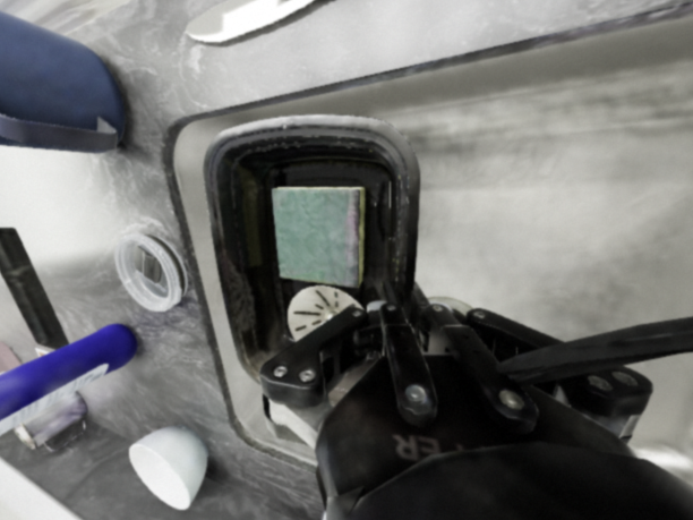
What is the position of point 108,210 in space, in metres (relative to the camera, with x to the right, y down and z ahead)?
(-0.276, -0.057, 0.274)

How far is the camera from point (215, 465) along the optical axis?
0.368 meters

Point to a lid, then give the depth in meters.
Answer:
(160, 281), 0.270 meters

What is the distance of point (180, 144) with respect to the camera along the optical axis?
0.235 m

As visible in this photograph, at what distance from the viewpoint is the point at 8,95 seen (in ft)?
0.516

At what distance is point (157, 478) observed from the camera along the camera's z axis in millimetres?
360

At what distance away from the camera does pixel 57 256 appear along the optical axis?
346 mm

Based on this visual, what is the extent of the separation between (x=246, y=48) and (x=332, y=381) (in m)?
0.221

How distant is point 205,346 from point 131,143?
0.748 feet

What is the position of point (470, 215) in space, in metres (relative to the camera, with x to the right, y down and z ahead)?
(0.144, -0.051, 0.284)

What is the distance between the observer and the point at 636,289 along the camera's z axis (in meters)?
0.250

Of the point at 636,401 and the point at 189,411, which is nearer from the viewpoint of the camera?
the point at 636,401

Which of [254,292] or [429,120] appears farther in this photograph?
[429,120]

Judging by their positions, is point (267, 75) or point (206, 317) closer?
point (267, 75)

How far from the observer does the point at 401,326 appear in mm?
100

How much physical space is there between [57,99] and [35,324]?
1.895 ft

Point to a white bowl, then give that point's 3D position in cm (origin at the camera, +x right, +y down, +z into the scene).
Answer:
(178, 465), at (-22.2, 27.1, 30.7)

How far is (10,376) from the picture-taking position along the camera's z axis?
0.758 feet

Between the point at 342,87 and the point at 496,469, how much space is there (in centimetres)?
19.8

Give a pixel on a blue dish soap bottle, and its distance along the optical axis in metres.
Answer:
(11, 394), 0.226 metres

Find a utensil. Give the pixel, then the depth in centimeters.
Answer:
(238, 13), 16.1 centimeters
